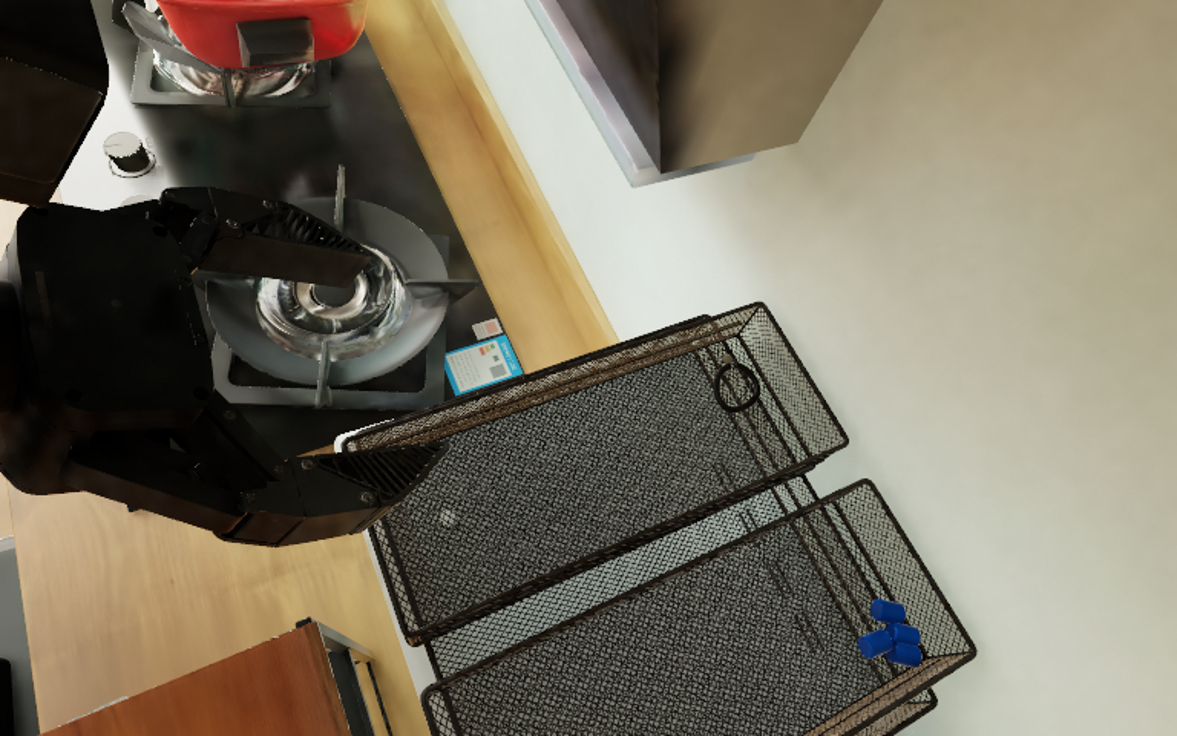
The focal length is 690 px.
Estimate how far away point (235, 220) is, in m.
0.292
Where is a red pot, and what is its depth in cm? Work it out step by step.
Pixel: (227, 25)
Edges: (256, 6), (256, 67)
Size in pixels = 67 - 6 = 61 px
Real size ≈ 6.3 cm
Depth = focal length · real size / size in pixels = 690 · 6.3 / 61 = 71.3 cm
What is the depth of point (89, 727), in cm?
35.3
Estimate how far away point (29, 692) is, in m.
1.110
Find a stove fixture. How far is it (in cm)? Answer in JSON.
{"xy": [152, 31], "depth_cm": 84.3}
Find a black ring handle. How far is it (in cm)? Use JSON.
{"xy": [722, 371], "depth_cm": 50.0}
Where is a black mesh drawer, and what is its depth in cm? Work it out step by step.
Pixel: (561, 511)
Edges: (372, 546), (798, 356)
Size in pixels = √((798 - 372)² + (546 - 356)²) = 466 px
Real size ≈ 30.4 cm
Depth = focal length · real size / size in pixels = 690 · 30.4 / 466 = 45.0 cm
